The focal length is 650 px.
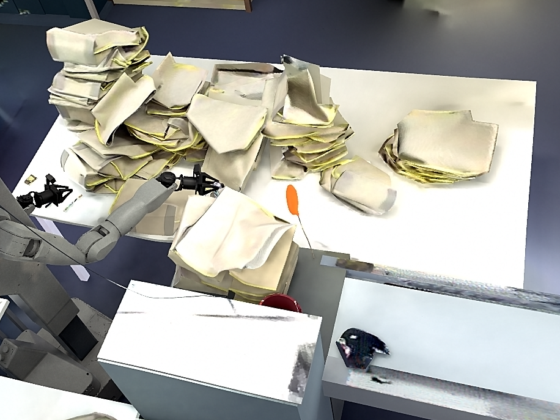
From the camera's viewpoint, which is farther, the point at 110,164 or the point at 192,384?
the point at 110,164

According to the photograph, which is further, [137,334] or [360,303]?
[360,303]

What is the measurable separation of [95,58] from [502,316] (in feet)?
7.089

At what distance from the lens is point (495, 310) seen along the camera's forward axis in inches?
93.23

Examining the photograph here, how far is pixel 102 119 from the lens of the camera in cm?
310.2

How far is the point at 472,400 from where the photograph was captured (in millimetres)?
2163

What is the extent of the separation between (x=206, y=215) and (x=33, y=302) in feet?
2.662

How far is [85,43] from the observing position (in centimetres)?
311.0

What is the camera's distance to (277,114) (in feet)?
9.245

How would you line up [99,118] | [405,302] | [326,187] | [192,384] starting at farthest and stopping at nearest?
[99,118] > [326,187] > [405,302] > [192,384]

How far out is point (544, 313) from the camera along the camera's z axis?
2338mm

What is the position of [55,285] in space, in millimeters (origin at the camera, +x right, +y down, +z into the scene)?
(-938, 317, 2689)

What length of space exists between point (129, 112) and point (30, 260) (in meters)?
0.959

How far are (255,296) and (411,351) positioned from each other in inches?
23.81

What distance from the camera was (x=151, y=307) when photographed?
2105 mm

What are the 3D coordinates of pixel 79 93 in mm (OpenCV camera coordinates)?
(-974, -566, 3157)

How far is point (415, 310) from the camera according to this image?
2.406 metres

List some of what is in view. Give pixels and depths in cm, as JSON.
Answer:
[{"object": "black cloth scrap", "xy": [364, 342], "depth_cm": 233.0}]
